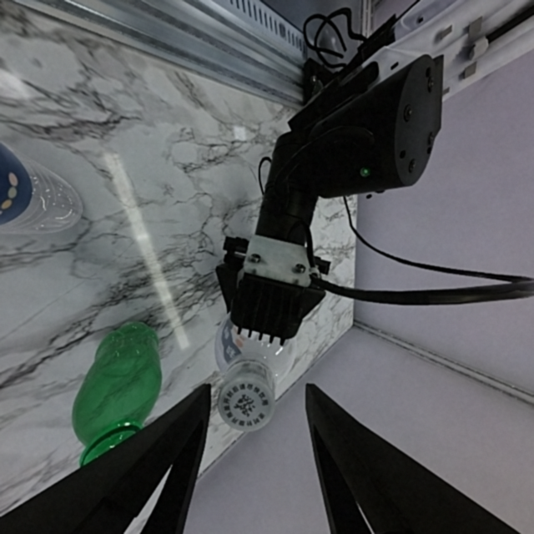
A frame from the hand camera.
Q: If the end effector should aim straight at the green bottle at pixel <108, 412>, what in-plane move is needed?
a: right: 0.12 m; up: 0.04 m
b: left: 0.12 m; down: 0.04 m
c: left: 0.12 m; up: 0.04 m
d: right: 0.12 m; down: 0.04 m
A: b
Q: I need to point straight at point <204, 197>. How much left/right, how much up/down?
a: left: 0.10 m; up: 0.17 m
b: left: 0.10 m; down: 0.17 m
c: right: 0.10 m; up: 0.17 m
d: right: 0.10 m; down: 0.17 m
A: a
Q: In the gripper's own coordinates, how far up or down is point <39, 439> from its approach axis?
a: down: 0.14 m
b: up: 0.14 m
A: a
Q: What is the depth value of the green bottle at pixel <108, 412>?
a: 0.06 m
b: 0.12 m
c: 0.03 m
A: b
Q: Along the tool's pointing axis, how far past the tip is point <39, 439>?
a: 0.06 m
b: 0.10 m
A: b
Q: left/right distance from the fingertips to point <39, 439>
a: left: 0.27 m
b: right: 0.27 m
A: a
